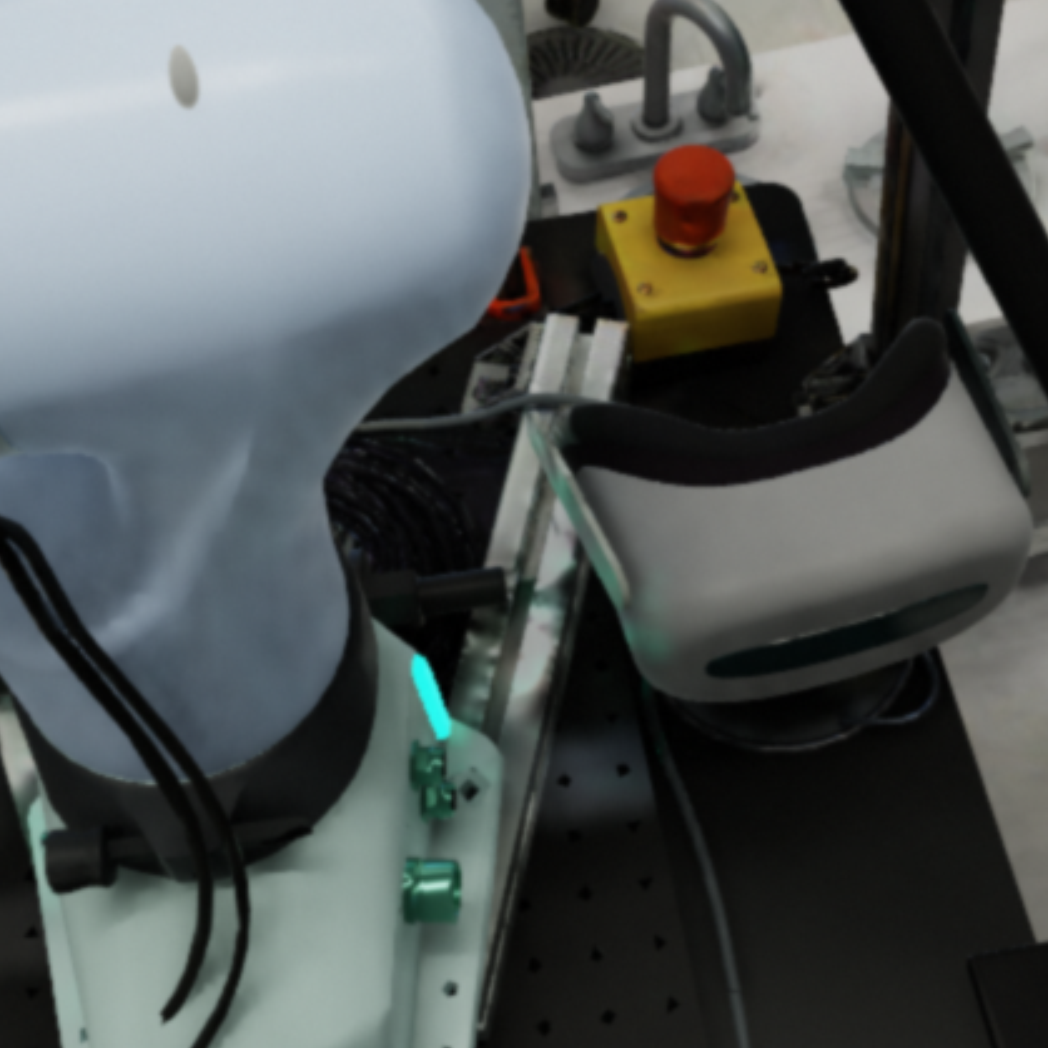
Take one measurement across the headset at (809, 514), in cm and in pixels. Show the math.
Real span ~ 17.4 cm
Edges: (594, 567), (1027, 462)
Span in pixels = sqrt((1027 - 594)**2 + (567 - 462)**2) = 446 px
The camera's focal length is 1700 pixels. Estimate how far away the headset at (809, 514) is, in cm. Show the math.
Depth = focal length * real span / span in pixels = 1700 * 17.4 / 446 = 66.3 cm
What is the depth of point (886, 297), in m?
0.755
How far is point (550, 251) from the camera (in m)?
0.897
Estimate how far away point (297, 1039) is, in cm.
55.4
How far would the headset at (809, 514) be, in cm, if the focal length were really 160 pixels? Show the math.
Depth = focal length * real span / span in pixels = 160 * 17.4 / 446 = 6.2 cm
